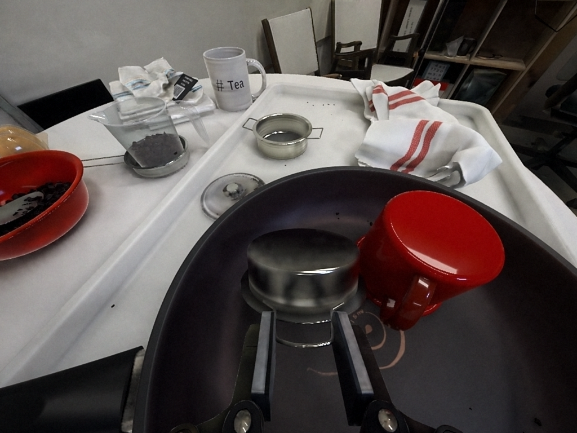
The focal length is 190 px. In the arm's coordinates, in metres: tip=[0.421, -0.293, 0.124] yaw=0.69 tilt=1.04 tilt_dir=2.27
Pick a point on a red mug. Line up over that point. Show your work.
Red mug: pixel (404, 255)
Going straight down, the gripper lands at: (298, 337)
Gap right in the image ≈ 0.069 m
Gap up in the image ≈ 0.040 m
Image right, in the arm's axes = (cos(yaw), sin(yaw)) = (cos(0.69), sin(0.69)) = (0.771, 0.637)
Image up, in the arm's axes = (-sin(yaw), cos(yaw)) = (-0.637, 0.771)
Move = gap right × image right + gap up × image up = 0.069 × (0.771, 0.637) + 0.040 × (-0.637, 0.771) = (0.028, 0.075) m
New position = tip + move = (0.421, -0.293) + (0.028, 0.075) = (0.449, -0.218) m
Distance to move = √(0.028² + 0.075²) = 0.080 m
Lined up before moving (within 0.02 m)? 0.080 ≥ 0.02, so no
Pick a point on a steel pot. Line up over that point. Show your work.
Steel pot: pixel (276, 131)
Going straight down, the gripper lands at: (298, 337)
Gap right in the image ≈ -0.033 m
Gap up in the image ≈ 0.333 m
Image right, in the arm's axes = (cos(yaw), sin(yaw)) = (cos(0.69), sin(0.69)) = (0.771, 0.637)
Image up, in the arm's axes = (-sin(yaw), cos(yaw)) = (-0.637, 0.771)
Move = gap right × image right + gap up × image up = -0.033 × (0.771, 0.637) + 0.333 × (-0.637, 0.771) = (-0.238, 0.236) m
New position = tip + move = (0.421, -0.293) + (-0.238, 0.236) = (0.183, -0.057) m
Distance to move = √((-0.238)² + 0.236²) = 0.335 m
Lined up before moving (within 0.02 m)? 0.335 ≥ 0.02, so no
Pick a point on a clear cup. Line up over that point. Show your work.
Clear cup: pixel (147, 143)
Going straight down, the gripper lands at: (298, 337)
Gap right in the image ≈ -0.199 m
Gap up in the image ≈ 0.219 m
Image right, in the arm's axes = (cos(yaw), sin(yaw)) = (cos(0.69), sin(0.69)) = (0.771, 0.637)
Image up, in the arm's axes = (-sin(yaw), cos(yaw)) = (-0.637, 0.771)
Move = gap right × image right + gap up × image up = -0.199 × (0.771, 0.637) + 0.219 × (-0.637, 0.771) = (-0.293, 0.042) m
New position = tip + move = (0.421, -0.293) + (-0.293, 0.042) = (0.128, -0.251) m
Distance to move = √((-0.293)² + 0.042²) = 0.296 m
Lined up before moving (within 0.02 m)? 0.296 ≥ 0.02, so no
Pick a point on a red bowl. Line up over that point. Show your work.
Red bowl: pixel (63, 170)
Going straight down, the gripper lands at: (298, 337)
Gap right in the image ≈ -0.320 m
Gap up in the image ≈ 0.194 m
Image right, in the arm's axes = (cos(yaw), sin(yaw)) = (cos(0.69), sin(0.69)) = (0.771, 0.637)
Image up, in the arm's axes = (-sin(yaw), cos(yaw)) = (-0.637, 0.771)
Move = gap right × image right + gap up × image up = -0.320 × (0.771, 0.637) + 0.194 × (-0.637, 0.771) = (-0.370, -0.054) m
New position = tip + move = (0.421, -0.293) + (-0.370, -0.054) = (0.051, -0.347) m
Distance to move = √((-0.370)² + (-0.054)²) = 0.374 m
Lined up before moving (within 0.02 m)? 0.374 ≥ 0.02, so no
